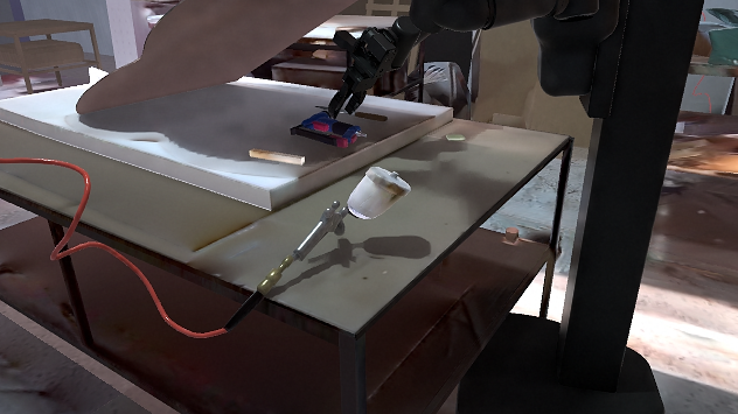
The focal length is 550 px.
**Question:** What distance separates the slab located at (188, 131) from the wooden batten located at (257, 153), in cm? A rough figure will do. Say it as you would aloud.
**Answer:** thirty-six centimetres

**Question:** What distance separates the spot at (573, 348) from the camera, in cm? A rough figure will do. Say it as you would aloud.
**Answer:** one hundred fifty-eight centimetres

**Question:** Depth reading at the red air hose located at (78, 247), in cm? A rough figure will do. Say it as you would aloud.
**Answer:** eighty-nine centimetres

**Question:** Need depth of the wooden batten located at (257, 153) from the camera. (Unit: cm) A rough figure will do. Say it as you would aloud.
**Answer:** one hundred forty-two centimetres

**Question:** The spot at (612, 204) and the slab located at (188, 131): how much farther off is the second one, in cm? A rough figure will do. Say it as you would aloud.
**Answer:** twenty-seven centimetres

**Question:** which is deeper the flat brown panel located at (223, 26) or the spray gun located at (374, 196)
**Answer:** the flat brown panel

